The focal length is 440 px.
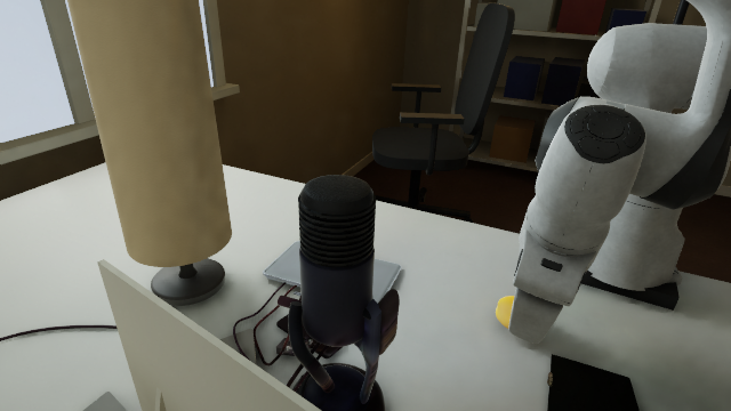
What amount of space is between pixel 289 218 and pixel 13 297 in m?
0.467

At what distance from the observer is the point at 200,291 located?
2.191 ft

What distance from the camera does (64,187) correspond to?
3.299 feet

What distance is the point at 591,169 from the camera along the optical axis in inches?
15.78

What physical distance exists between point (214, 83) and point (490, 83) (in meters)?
1.101

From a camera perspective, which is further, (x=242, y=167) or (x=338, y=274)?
(x=242, y=167)

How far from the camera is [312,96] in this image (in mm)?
2267

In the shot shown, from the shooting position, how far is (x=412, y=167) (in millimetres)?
1980

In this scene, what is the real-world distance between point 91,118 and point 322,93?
1324 mm

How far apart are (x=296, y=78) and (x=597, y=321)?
1772 mm

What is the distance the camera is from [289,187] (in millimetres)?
1046

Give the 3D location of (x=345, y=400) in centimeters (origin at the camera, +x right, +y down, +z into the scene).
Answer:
(-2.2, 21.9, 49.0)

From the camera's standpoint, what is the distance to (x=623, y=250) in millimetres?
690

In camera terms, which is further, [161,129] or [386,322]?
[161,129]

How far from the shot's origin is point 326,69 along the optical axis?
2.333 metres

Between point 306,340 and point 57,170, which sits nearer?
point 306,340

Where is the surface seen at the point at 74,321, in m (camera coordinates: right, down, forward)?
(-0.417, 0.166, 0.626)
